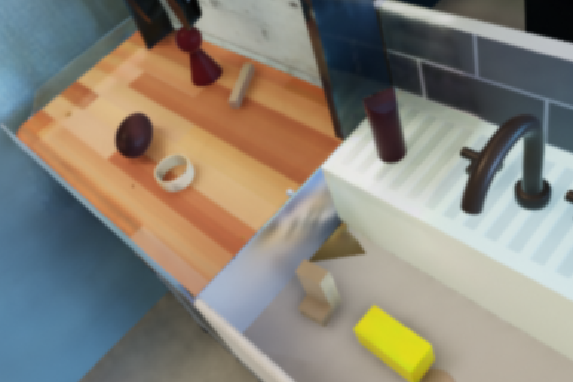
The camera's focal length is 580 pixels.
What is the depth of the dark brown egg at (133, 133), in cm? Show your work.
Physical size ~ 4.7 cm
Edges: (133, 114), (133, 157)
Size in the image = 157 - 114 = 43 px
Distance = focal length * physical size / size in the image = 580 * 4.7 / 43 = 63.4 cm
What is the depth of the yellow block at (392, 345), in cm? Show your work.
Physical size ~ 3.4 cm
Edges: (382, 359), (406, 328)
Size in the image = sqrt((406 - 382)**2 + (359 - 328)**2) = 39 px
Distance = focal length * physical size / size in the image = 580 * 3.4 / 39 = 50.6 cm
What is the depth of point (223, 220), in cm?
53.9
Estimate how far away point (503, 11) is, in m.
1.40
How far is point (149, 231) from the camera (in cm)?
56.1
